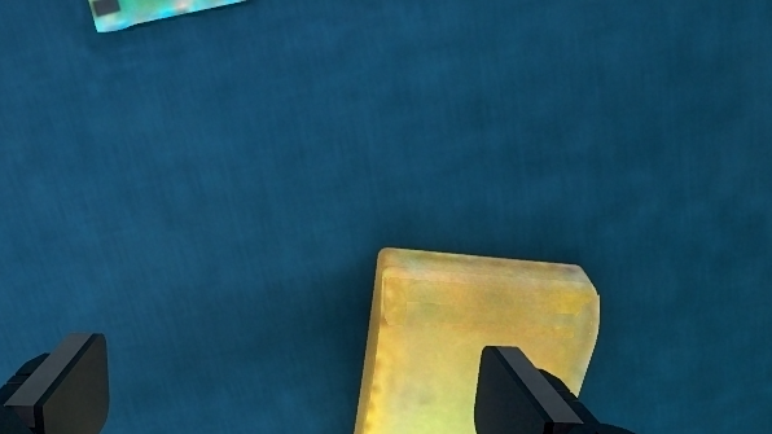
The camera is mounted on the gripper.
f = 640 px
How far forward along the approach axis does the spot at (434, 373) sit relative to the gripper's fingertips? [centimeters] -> 4.7
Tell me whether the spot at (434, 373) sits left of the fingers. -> No.
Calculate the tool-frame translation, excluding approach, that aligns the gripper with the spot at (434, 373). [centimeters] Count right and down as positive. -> [4.5, 2.4]
